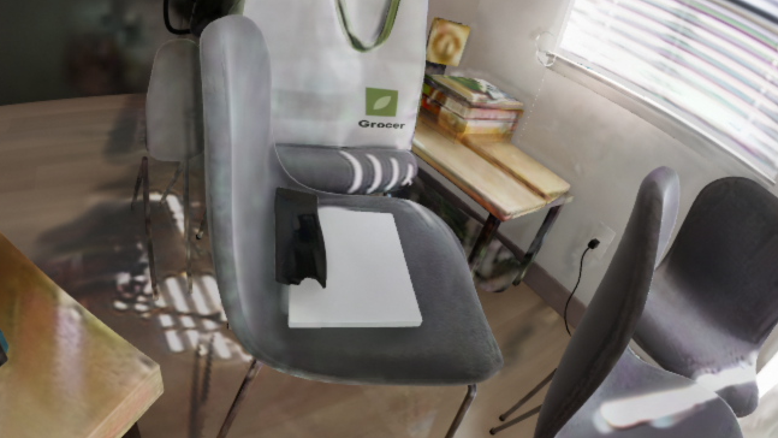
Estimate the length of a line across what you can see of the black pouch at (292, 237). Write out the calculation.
Actual size: about 8.1 cm
Edges: (274, 237), (323, 237)
Size in the image = 323 - 274 = 49 px
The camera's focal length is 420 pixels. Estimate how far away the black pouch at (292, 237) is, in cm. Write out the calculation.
Distance = focal length * actual size / size in the image = 420 * 8.1 / 49 = 69.4 cm
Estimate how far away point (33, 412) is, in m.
0.142
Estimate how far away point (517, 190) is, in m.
1.162
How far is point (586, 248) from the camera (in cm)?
131.5
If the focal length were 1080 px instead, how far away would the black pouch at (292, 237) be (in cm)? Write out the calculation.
Distance = focal length * actual size / size in the image = 1080 * 8.1 / 49 = 178.5 cm
